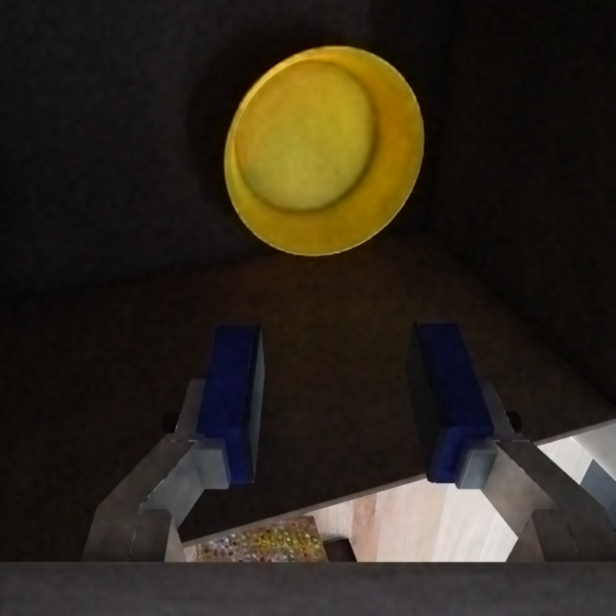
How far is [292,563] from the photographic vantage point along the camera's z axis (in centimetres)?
7.3

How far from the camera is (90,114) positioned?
0.874 feet

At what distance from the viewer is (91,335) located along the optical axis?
0.28 metres

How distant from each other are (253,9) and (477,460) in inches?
10.13

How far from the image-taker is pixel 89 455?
0.21 m

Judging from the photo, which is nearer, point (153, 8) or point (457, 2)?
point (153, 8)

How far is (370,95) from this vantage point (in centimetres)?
29.8

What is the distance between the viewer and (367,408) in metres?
0.23

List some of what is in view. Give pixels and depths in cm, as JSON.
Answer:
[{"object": "yellow bowl", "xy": [337, 166], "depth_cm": 32.0}]

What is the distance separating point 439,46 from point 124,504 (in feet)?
1.02

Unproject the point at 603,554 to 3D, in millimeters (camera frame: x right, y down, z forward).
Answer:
(49, 41, 81)

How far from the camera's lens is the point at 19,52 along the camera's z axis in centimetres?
24.2

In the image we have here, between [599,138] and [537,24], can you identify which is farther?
[537,24]

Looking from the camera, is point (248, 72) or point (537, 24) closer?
point (537, 24)

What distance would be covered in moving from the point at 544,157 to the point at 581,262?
56 millimetres

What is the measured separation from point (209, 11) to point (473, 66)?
151 mm

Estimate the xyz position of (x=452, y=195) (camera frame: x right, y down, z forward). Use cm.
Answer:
(9.8, -7.6, 33.1)

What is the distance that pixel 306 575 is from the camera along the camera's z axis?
0.07m
